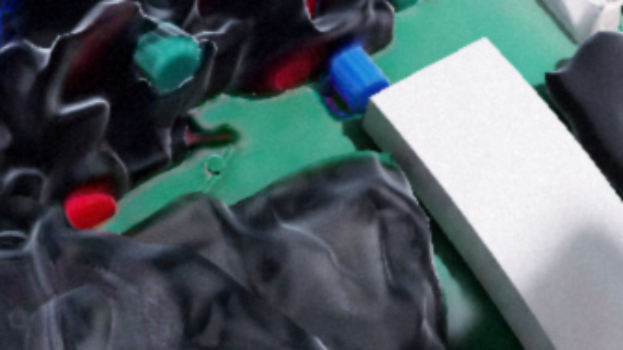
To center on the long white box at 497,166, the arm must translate right.
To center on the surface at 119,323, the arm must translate left.
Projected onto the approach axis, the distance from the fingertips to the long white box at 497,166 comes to 22.0 cm.
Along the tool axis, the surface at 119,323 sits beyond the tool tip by 10.0 cm.
